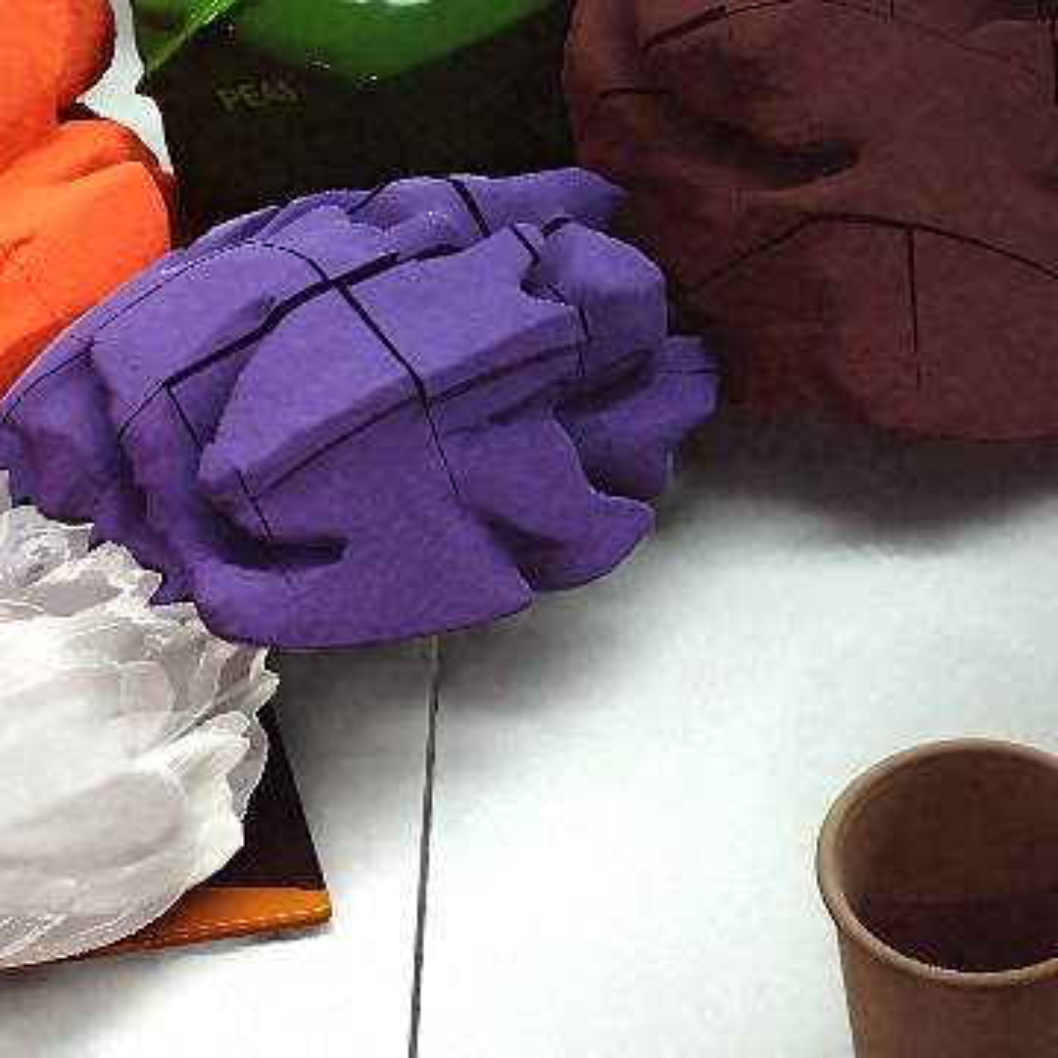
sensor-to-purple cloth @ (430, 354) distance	1.43 m.
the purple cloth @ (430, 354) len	0.20 m.
